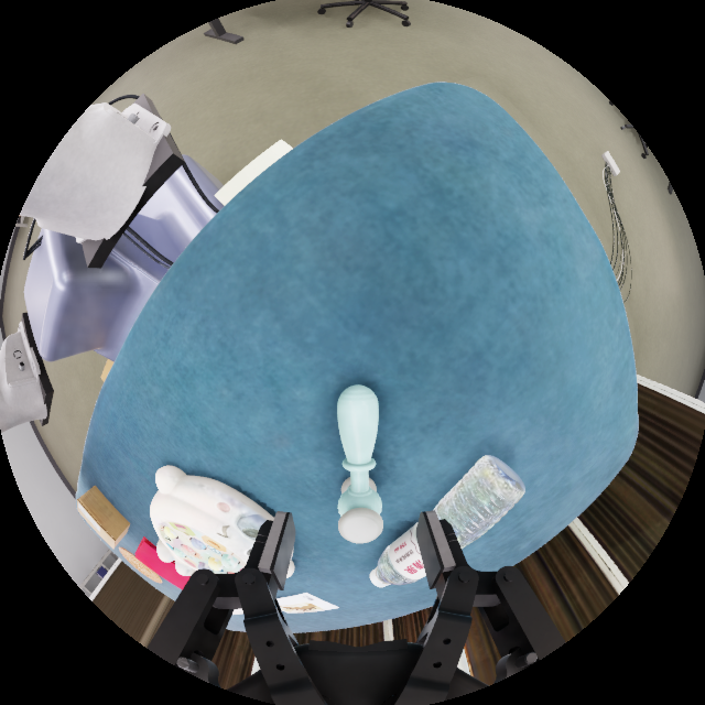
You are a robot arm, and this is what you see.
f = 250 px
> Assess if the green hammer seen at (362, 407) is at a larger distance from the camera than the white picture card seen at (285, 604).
no
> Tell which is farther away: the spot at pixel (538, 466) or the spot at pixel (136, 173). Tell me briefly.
Farther: the spot at pixel (538, 466)
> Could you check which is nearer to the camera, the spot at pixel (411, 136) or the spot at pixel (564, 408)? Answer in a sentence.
That would be the spot at pixel (411, 136).
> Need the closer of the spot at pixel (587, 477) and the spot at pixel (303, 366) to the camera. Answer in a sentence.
The closer one is the spot at pixel (303, 366).
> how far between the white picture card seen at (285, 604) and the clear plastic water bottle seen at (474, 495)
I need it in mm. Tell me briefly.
Roughly 459 mm in a straight line.
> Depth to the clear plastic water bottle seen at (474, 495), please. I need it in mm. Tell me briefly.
181 mm, roughly.
